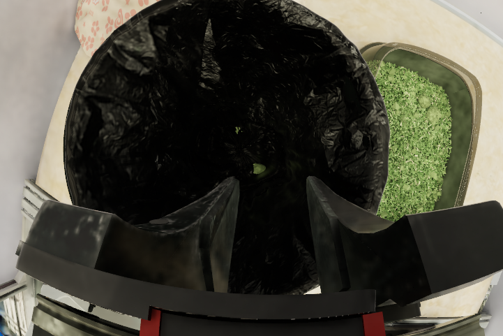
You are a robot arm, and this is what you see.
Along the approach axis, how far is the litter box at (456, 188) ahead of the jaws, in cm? 11.0 centimetres
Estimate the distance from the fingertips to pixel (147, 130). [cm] 18.0 centimetres
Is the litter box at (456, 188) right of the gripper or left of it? right
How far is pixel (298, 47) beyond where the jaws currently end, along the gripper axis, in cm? 11.0 centimetres
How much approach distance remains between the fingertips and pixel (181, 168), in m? 0.098 metres
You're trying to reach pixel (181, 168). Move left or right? left
